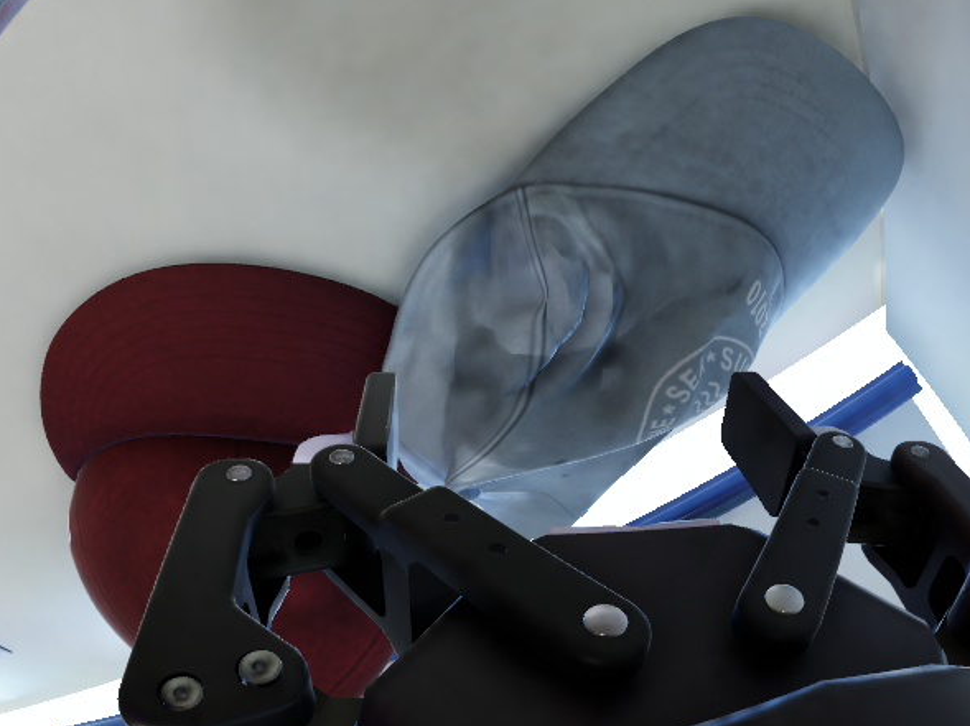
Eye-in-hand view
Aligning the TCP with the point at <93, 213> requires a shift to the left.
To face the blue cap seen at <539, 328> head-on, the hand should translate 0.3 cm to the left and 0.6 cm up.
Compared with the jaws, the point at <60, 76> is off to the left.
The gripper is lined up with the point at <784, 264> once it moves 9.1 cm to the right and 2.3 cm up.
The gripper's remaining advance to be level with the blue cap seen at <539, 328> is 2.4 cm.
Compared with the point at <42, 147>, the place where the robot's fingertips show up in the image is lower.
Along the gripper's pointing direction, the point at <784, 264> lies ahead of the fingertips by 4.7 cm.
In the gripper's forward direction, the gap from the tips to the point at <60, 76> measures 1.7 cm.
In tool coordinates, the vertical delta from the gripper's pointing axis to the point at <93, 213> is 4.3 cm up.
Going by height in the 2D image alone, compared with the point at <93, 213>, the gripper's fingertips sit lower.
